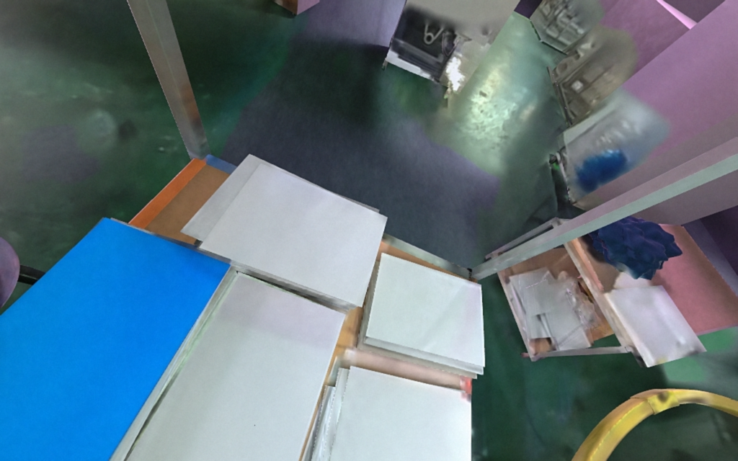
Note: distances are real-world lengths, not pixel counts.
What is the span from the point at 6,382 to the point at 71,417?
104 millimetres

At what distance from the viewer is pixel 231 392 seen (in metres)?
0.448

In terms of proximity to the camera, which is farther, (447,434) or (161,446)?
(447,434)

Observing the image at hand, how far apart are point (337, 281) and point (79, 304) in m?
0.440

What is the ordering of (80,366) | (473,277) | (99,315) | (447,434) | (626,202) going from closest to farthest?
1. (80,366)
2. (99,315)
3. (626,202)
4. (447,434)
5. (473,277)

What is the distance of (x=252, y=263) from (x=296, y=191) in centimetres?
20.8

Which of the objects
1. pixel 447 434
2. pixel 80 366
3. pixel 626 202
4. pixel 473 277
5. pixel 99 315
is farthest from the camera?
pixel 473 277

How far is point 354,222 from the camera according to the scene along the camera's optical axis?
642mm

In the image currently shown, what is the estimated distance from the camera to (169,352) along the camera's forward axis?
427mm

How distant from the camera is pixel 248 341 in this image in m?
0.493

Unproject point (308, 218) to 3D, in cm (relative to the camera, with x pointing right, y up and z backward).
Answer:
(-14.7, 2.9, -60.5)

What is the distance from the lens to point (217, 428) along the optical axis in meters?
0.421

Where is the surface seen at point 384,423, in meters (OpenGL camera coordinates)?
(0.036, -0.448, -0.580)

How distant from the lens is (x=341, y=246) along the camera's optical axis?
600 millimetres

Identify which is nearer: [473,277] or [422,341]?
[422,341]

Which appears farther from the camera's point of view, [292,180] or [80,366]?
[292,180]

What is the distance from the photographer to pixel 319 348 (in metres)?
0.526

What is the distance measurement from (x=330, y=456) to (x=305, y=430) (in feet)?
0.430

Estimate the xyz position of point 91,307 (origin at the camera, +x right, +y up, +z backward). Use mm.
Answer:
(-470, -131, -423)

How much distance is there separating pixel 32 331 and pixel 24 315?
3.2cm

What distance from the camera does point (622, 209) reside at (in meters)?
0.497

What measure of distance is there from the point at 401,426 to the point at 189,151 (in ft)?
3.052

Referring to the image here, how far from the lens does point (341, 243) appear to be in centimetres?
60.4
